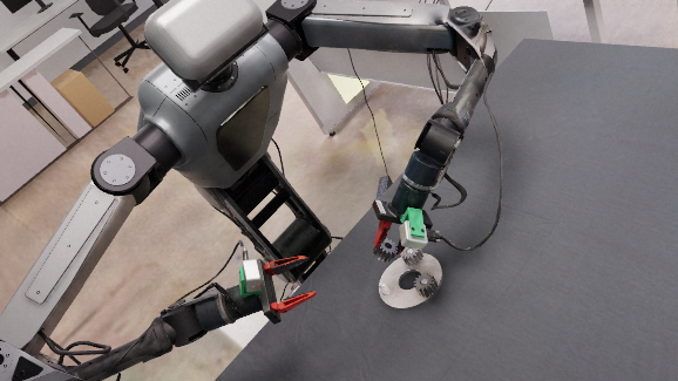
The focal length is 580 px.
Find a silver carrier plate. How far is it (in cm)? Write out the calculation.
Position in the image: (387, 285)
Edges: (379, 288), (443, 276)
Size in pixels = sqrt((443 - 379)**2 + (288 - 276)**2) = 65 px
Real size ~ 13.1 cm
Distance from the camera = focal length * real size / size in pixels = 580 * 13.1 / 65 = 116.9 cm
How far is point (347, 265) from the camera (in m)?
1.30
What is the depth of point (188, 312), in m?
1.00
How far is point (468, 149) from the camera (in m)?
1.40
